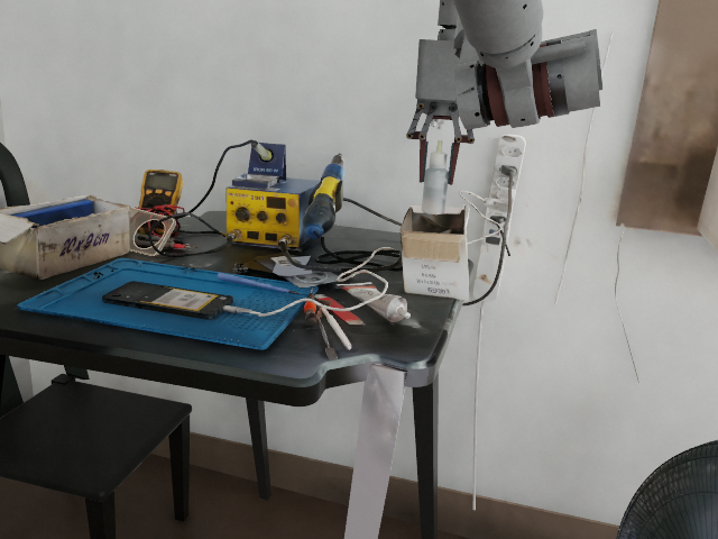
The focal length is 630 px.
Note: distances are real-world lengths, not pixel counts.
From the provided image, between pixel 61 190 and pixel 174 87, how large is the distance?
0.446m

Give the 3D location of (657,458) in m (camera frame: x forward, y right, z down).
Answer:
(1.349, 0.640, 0.405)

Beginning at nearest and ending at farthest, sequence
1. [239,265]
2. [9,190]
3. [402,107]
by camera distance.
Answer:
[239,265] → [402,107] → [9,190]

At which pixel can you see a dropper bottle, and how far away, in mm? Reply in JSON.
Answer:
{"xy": [436, 200], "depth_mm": 946}

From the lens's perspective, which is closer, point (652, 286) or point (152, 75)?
point (652, 286)

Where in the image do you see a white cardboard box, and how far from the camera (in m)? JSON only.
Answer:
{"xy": [112, 225], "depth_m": 1.046}

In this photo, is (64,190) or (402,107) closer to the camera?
(402,107)

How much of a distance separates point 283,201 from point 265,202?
3.5 cm

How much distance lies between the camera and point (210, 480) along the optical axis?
1.681 meters

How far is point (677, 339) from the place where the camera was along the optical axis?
49.92 inches

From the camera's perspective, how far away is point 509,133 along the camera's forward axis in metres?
1.251

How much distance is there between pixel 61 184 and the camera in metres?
1.614

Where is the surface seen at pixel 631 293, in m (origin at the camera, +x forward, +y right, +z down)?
(1.269, 0.549, 0.049)

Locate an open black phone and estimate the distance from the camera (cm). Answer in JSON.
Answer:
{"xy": [202, 305], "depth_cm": 85.9}

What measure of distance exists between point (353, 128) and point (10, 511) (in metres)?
1.235

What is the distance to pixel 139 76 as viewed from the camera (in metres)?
1.460

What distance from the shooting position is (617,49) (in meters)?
1.155

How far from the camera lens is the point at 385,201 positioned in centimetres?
136.8

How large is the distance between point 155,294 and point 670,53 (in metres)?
0.963

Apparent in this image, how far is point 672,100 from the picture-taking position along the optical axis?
3.712 ft

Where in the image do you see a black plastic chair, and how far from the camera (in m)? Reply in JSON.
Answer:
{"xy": [76, 429], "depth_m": 1.328}
